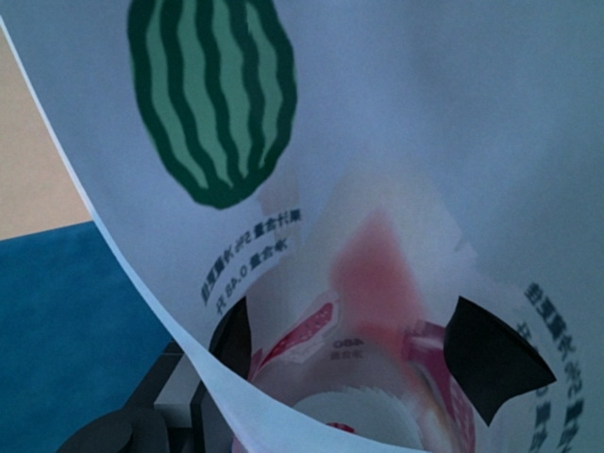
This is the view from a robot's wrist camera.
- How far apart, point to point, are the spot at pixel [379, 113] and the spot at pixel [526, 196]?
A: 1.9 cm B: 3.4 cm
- B: 3.4 cm
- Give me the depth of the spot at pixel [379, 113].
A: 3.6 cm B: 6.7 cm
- B: 6.7 cm
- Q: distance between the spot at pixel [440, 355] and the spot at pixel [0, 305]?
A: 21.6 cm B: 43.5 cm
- A: 21.6 cm
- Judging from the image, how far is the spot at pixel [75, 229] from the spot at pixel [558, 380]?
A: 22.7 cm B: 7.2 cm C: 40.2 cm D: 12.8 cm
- A: 22.7 cm
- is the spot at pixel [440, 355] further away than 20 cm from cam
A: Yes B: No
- B: No
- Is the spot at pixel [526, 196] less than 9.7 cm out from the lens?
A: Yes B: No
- A: Yes
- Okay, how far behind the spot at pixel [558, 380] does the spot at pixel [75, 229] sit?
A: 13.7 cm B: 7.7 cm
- A: 13.7 cm
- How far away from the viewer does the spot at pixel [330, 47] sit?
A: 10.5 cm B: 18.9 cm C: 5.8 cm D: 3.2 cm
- C: 5.8 cm
